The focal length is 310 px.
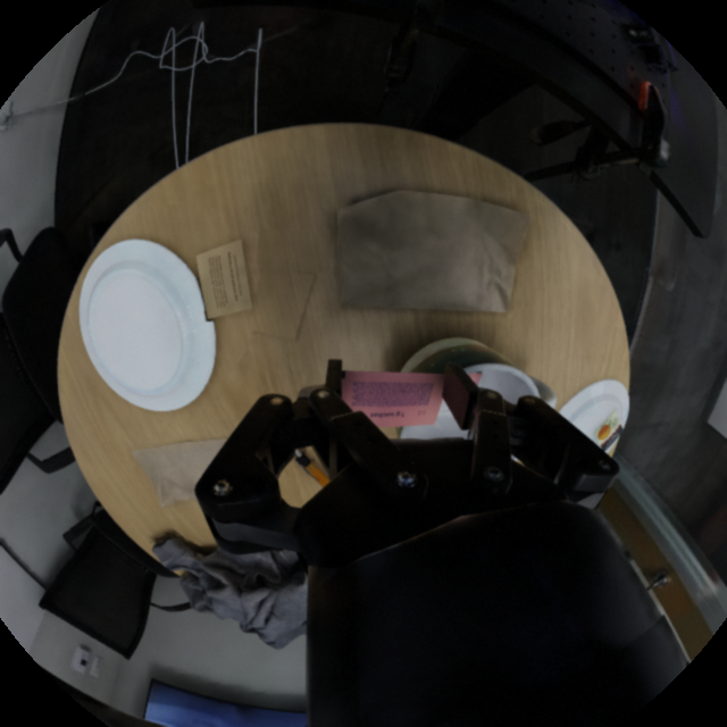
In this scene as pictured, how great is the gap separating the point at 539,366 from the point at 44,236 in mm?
959

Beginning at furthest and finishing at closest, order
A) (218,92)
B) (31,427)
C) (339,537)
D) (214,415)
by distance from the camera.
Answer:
(218,92), (31,427), (214,415), (339,537)

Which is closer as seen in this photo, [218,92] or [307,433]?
[307,433]

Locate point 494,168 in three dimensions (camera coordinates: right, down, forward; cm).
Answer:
(11.7, -17.3, 21.6)

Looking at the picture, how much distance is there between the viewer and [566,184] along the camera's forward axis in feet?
2.728

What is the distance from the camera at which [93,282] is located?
222 millimetres

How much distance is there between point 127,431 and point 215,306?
0.739ft

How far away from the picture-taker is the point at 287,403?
0.114 meters

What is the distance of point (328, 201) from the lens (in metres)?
0.225

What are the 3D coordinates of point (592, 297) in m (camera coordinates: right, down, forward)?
(0.257, -0.075, 0.270)

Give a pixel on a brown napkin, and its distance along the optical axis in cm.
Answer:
(404, 249), 24.4 cm

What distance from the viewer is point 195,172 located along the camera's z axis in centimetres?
20.2

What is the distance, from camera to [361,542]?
0.063 metres

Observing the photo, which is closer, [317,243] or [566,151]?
[317,243]

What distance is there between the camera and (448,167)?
216 millimetres

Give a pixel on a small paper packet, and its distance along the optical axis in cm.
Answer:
(218, 299), 24.8 cm

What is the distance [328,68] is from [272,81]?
0.186 meters

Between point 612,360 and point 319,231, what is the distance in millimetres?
384

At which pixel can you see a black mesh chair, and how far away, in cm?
(109,562), 77.6 cm

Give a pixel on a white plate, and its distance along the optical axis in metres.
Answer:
(158,316), 0.239 metres

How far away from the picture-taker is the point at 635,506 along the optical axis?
93.9 cm
